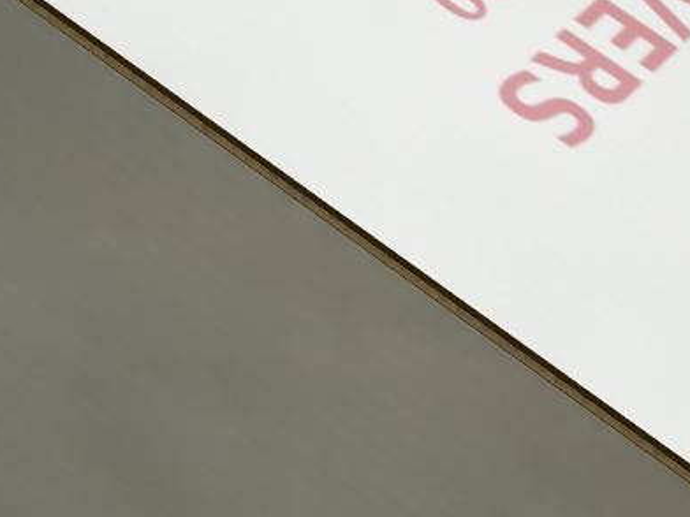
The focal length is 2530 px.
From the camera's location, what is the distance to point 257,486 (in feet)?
2.47

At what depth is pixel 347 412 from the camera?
71.3cm

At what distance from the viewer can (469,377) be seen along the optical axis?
0.68m

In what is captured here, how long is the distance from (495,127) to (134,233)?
0.351 ft

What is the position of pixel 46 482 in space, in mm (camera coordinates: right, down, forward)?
(-95, 71, 809)

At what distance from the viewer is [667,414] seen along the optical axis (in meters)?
0.66

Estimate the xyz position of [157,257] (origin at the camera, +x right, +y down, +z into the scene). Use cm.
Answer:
(-5.3, 0.0, 72.3)

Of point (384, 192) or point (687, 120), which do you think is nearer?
point (384, 192)

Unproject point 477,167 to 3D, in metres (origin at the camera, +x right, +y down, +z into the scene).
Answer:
(0.037, -0.025, 0.700)

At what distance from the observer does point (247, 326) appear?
2.353 feet

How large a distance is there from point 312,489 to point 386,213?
0.10 meters

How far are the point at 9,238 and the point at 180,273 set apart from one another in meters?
0.06

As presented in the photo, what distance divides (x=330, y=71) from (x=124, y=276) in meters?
0.09

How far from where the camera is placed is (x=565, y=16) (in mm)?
746

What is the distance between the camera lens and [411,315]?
2.227 ft

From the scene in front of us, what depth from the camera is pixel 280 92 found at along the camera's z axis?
27.48 inches

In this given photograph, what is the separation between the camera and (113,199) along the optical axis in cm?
72.0

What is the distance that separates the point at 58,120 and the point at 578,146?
147 mm
